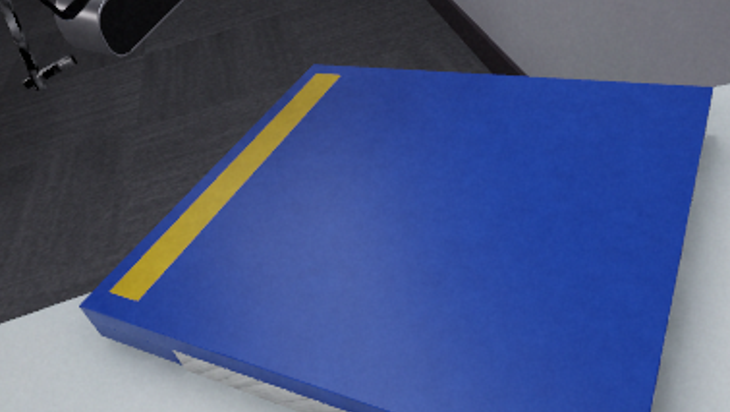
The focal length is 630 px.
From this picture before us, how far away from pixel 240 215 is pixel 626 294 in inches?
3.76

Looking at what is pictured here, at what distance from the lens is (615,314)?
11.8 centimetres

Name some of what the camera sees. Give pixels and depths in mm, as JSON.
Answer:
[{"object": "blue rectangular panel", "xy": [416, 223], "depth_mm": 148}]

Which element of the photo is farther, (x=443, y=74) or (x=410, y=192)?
(x=443, y=74)

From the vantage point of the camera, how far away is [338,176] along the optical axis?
169 mm

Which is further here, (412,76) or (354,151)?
(412,76)

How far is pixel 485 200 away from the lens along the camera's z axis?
0.491 feet

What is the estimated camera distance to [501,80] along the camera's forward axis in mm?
189

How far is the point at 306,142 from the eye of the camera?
18.5 centimetres

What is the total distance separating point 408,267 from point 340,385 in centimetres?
3.2

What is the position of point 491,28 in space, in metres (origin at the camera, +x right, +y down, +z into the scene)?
(0.298, -0.419, 1.487)

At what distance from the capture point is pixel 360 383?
0.12 m

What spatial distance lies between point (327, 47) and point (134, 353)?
1.77 m

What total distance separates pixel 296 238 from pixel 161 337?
0.126ft

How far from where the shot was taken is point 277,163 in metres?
0.18

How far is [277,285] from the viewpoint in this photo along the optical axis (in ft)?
0.47

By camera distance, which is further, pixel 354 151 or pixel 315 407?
pixel 354 151

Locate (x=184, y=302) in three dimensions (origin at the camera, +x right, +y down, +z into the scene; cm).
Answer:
(-4.2, 2.2, 14.4)
